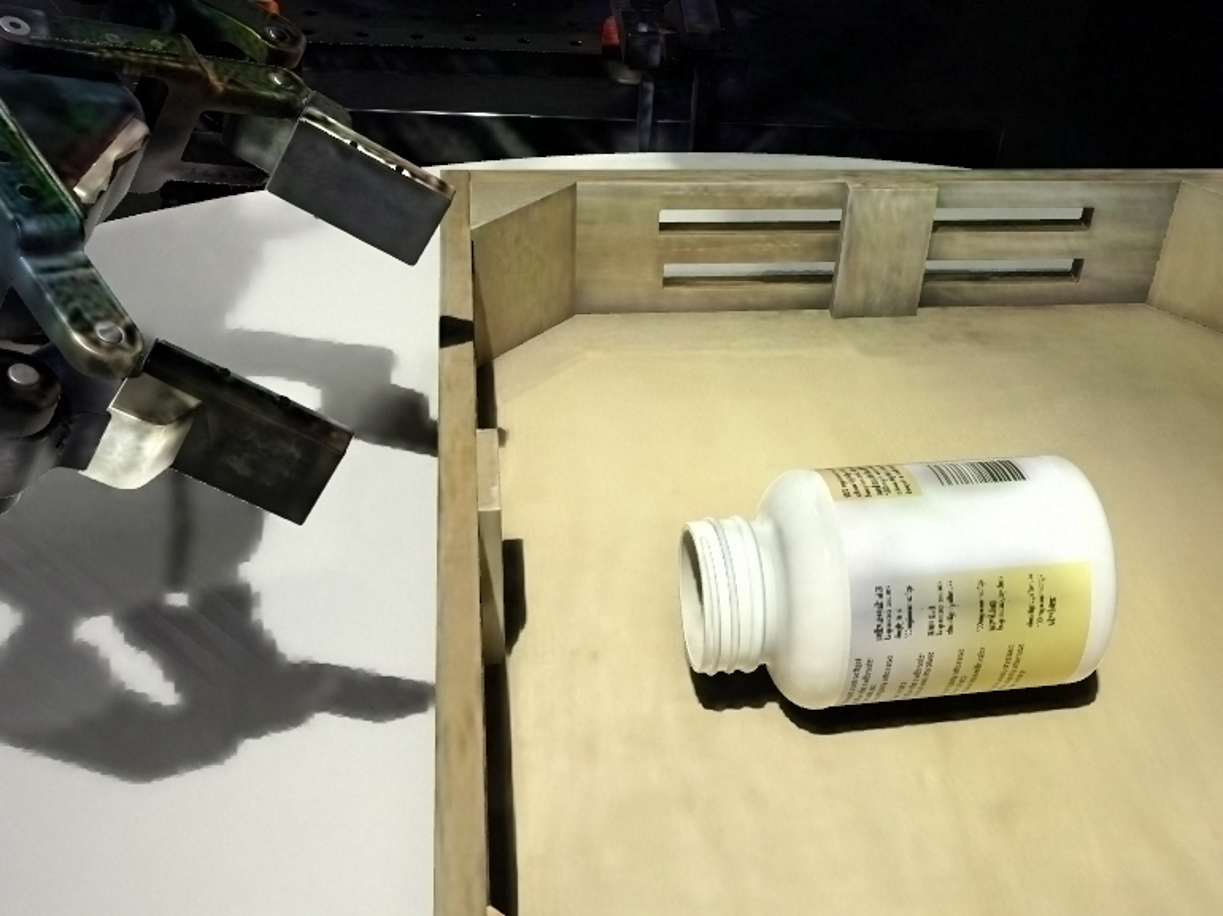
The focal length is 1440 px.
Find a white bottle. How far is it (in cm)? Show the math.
Position in the image: (804, 592)
Edges: (679, 601), (1116, 558)
Apparent span = sqrt((1116 - 679)**2 + (601 - 558)**2) = 439 px
Real span ~ 10.4 cm
Depth = focal length * real span / apparent span = 1440 * 10.4 / 439 = 34.1 cm
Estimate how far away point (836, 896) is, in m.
0.30
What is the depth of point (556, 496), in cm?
40.0
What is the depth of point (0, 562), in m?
0.36
